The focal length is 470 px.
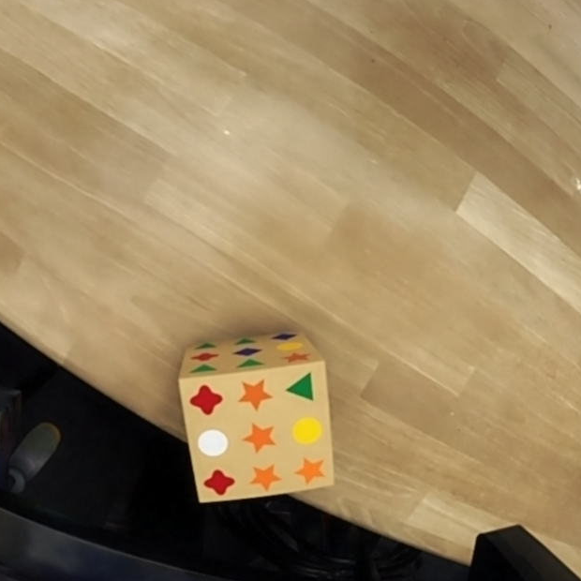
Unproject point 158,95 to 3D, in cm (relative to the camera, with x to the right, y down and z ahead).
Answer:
(-6.4, -9.5, 21.2)

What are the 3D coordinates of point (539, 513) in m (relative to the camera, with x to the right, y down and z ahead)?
(0.174, 0.159, 0.277)

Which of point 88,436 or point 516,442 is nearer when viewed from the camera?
point 516,442

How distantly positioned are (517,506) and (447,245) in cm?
18.5

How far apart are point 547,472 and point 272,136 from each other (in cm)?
27.4

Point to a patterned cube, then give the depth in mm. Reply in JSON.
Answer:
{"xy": [236, 419], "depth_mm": 179}

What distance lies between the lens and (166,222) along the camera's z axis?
0.221 meters

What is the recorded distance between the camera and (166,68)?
8.30 inches

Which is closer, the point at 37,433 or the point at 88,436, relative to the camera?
the point at 37,433

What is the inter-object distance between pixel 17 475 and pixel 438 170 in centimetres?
36.9

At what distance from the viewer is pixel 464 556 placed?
0.893ft

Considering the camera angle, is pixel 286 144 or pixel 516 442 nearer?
pixel 286 144

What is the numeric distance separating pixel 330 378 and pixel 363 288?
0.049 metres

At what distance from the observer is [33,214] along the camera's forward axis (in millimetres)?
211

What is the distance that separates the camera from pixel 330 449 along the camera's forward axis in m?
0.186

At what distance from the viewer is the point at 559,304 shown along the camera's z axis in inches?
10.11

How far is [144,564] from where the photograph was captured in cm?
23.7

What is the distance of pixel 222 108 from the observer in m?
0.217
